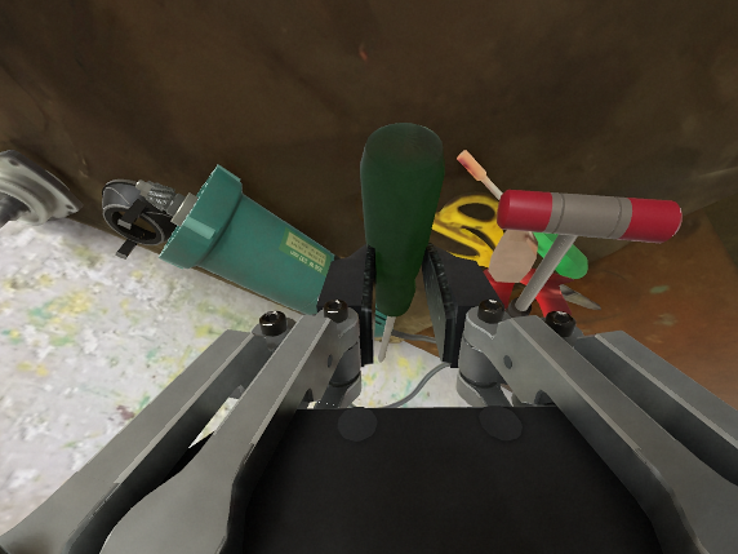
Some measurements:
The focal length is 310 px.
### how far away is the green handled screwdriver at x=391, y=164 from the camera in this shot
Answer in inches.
3.2 in

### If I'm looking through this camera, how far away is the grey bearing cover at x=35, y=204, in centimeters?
26.1 cm

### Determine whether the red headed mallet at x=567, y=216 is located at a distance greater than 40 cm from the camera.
No

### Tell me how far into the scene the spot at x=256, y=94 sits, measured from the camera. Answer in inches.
8.0 in

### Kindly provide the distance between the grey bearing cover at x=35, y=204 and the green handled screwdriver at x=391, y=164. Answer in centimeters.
33.2 cm

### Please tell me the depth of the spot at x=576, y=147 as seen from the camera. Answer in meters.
0.204 m

